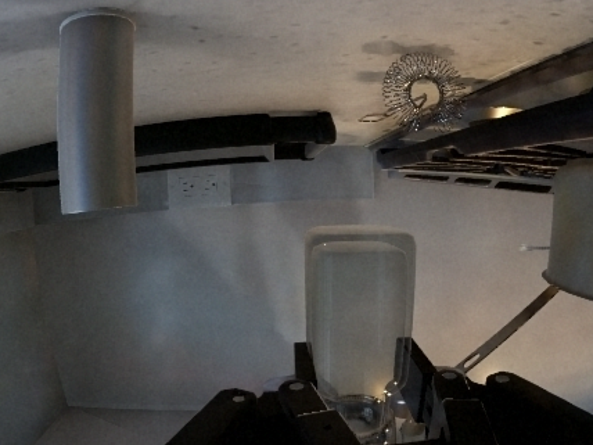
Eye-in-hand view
Input: Estimate depth: pixel (268, 244).
Output: Roughly 715 mm from the viewpoint.
Input: Compute the norm of the vector from the metal canister at pixel (90, 50) to pixel (546, 110).
Output: That's roughly 232 mm.
Input: Taking pixel (463, 56) as the closer one, how much farther is pixel (136, 412)?
Output: About 521 mm further away.
Input: How far would I have to move to get from the clear glass container at pixel (374, 265) to pixel (79, 232) in a straight line?
Output: Looks like 731 mm.
Input: What is the depth value of the clear glass container at pixel (374, 265)?
Output: Close to 128 mm.
Input: How far off is pixel (463, 56) from pixel (268, 244)?
Output: Approximately 557 mm.
Input: Figure out the depth difference between pixel (546, 110) and the closer metal canister at pixel (90, 50)
Output: It's 69 mm farther away.
